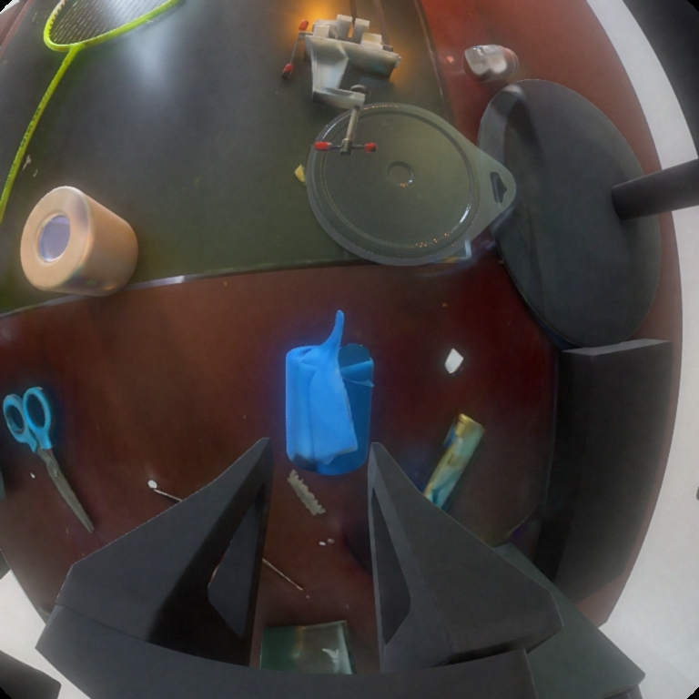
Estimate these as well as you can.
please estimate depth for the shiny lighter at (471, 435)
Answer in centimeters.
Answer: 22.5cm
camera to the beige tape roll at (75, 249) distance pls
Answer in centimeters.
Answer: 12.6cm
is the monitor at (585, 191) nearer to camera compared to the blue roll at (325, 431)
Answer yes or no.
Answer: no
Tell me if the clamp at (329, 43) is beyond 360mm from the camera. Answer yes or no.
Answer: no
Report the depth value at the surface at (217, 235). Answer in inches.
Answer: 7.8in
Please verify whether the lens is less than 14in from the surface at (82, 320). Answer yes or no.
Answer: yes
